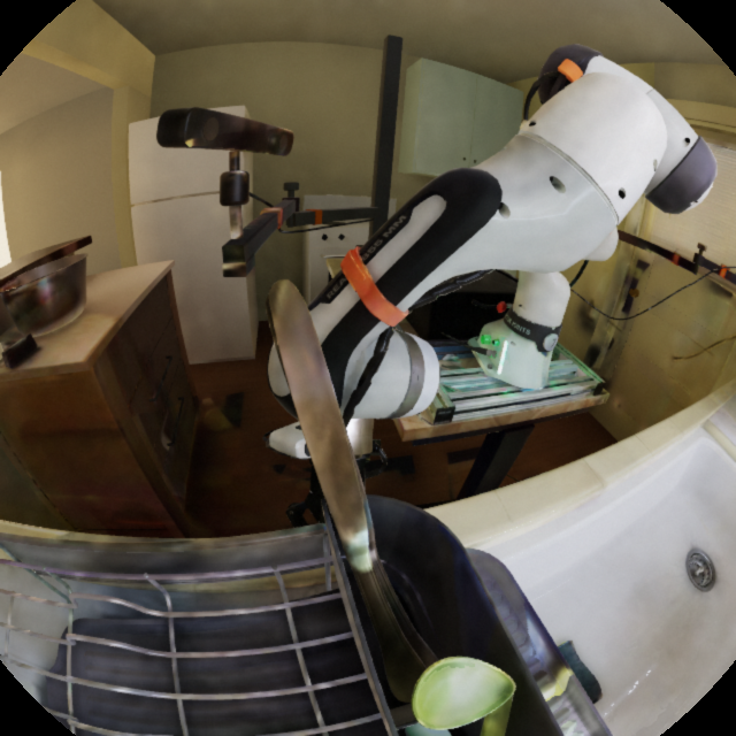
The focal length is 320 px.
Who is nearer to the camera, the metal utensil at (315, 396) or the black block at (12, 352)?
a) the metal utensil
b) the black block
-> a) the metal utensil
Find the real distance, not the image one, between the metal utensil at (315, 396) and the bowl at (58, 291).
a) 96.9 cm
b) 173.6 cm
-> a) 96.9 cm
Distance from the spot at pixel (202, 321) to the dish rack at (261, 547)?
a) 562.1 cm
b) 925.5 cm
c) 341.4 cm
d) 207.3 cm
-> d) 207.3 cm
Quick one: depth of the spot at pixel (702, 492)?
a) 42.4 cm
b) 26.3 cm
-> a) 42.4 cm
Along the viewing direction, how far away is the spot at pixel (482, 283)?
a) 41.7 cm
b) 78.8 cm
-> b) 78.8 cm
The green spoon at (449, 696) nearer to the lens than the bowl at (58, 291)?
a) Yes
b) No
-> a) Yes
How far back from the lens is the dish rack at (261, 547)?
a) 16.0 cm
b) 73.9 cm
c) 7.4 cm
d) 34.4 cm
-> a) 16.0 cm
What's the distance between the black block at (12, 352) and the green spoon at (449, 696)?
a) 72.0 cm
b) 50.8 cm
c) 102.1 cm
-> c) 102.1 cm
